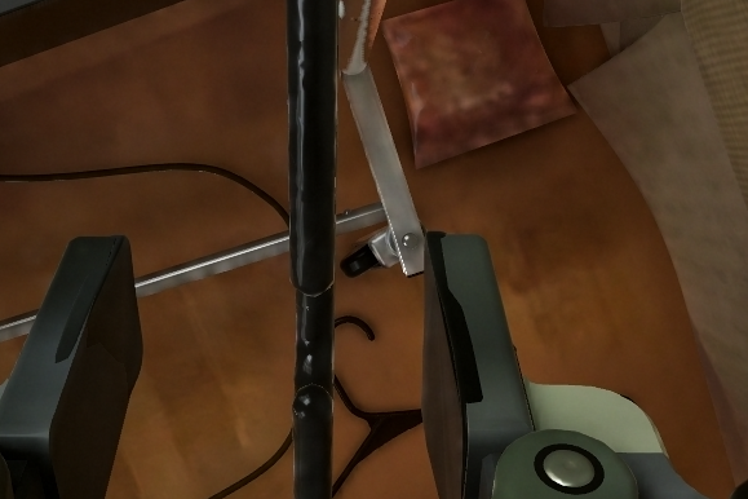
Prompt: State the gripper-frame displacement from the fingertips to the glossy black rod seen at column 315, row 226. [inches]
Response: 0.2 inches right, 0.1 inches up and 0.5 inches forward, relative to the hand.

Prompt: In the direction the gripper is pointing, how far off is the surface at column 342, row 38? [inches]
Response: 16.9 inches from the fingertips.

Prompt: How big is the gap between the gripper tips and the surface at column 32, row 12? [inches]
Response: 13.7 inches from the fingertips.

Prompt: Check whether the surface at column 342, row 38 lies right of the TCP. Answer yes or no.
Response: yes

